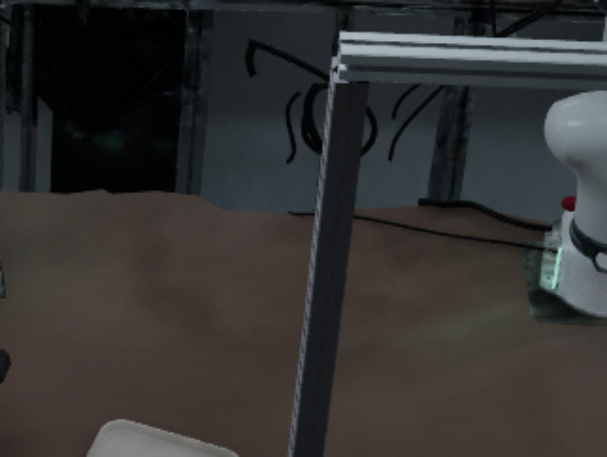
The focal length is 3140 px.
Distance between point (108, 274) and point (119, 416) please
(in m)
0.31 m

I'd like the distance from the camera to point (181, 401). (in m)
4.71 m

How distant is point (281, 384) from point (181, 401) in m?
0.16 m

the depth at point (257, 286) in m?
4.91 m

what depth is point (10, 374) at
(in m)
4.72 m

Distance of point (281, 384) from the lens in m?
4.75 m

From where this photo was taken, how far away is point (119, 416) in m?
4.67 m

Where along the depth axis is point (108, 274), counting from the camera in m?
4.90 m

